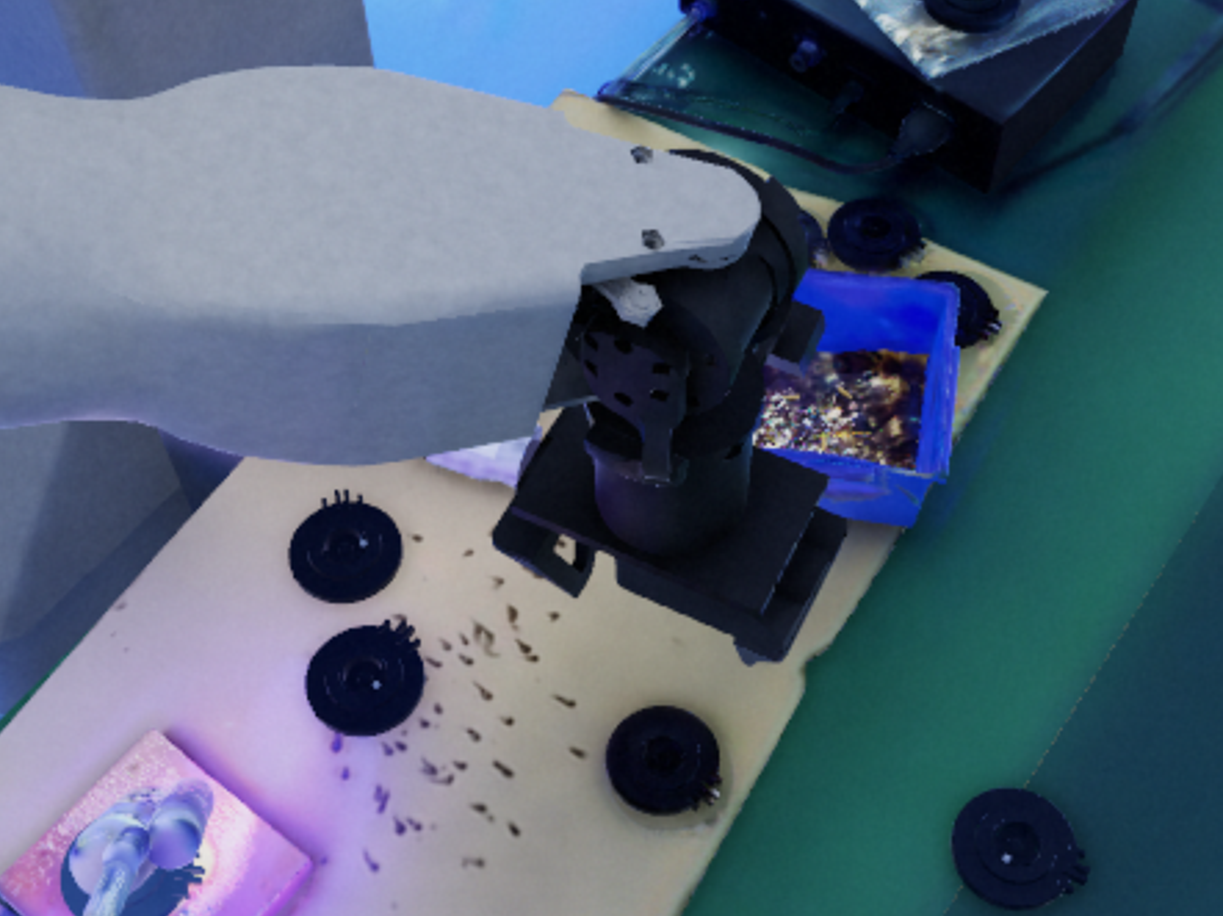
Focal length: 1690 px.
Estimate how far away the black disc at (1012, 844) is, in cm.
70.7
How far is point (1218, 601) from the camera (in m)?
0.810
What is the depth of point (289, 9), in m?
0.847
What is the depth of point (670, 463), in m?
0.553
